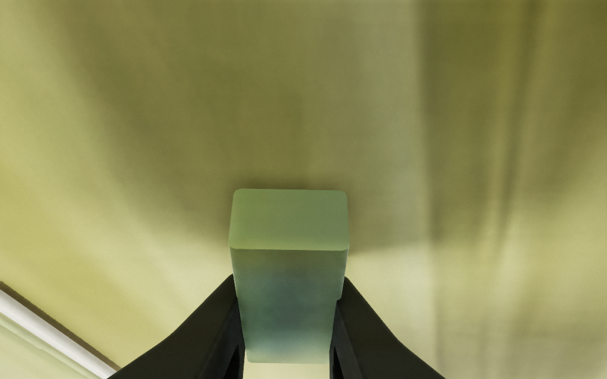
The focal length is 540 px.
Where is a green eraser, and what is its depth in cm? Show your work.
Position in the image: (297, 240)
Endpoints: (233, 275), (344, 277)
Apparent size = √((344 - 233)² + (277 - 275)²) = 111 px
Actual size ≈ 1.9 cm
Distance from the camera = focal length × actual size / apparent size = 540 × 1.9 / 111 = 9.2 cm
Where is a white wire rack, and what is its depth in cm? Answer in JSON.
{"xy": [18, 311], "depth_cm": 14.7}
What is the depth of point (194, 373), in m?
0.069
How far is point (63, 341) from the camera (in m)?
0.163
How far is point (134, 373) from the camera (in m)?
0.069
